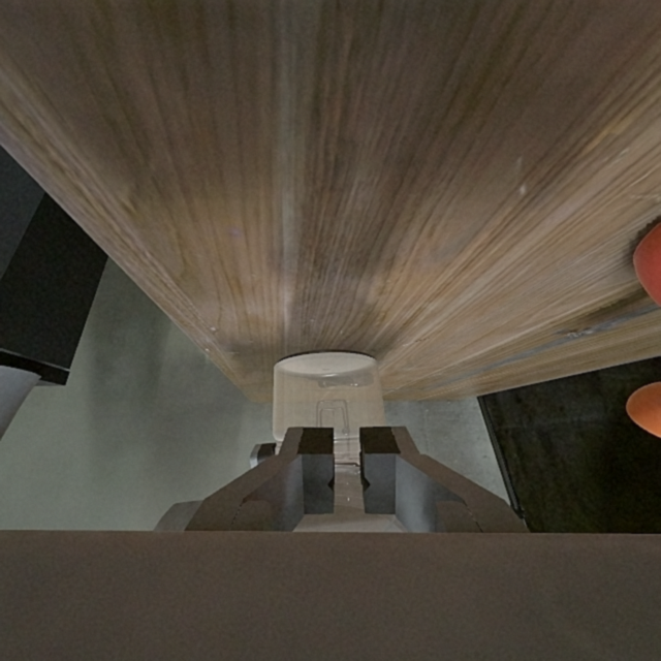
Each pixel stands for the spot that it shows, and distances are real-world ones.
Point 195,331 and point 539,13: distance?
30.4 cm
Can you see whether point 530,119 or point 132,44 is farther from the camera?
point 530,119
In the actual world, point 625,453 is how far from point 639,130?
69.3 cm
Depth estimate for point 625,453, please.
51.7 cm
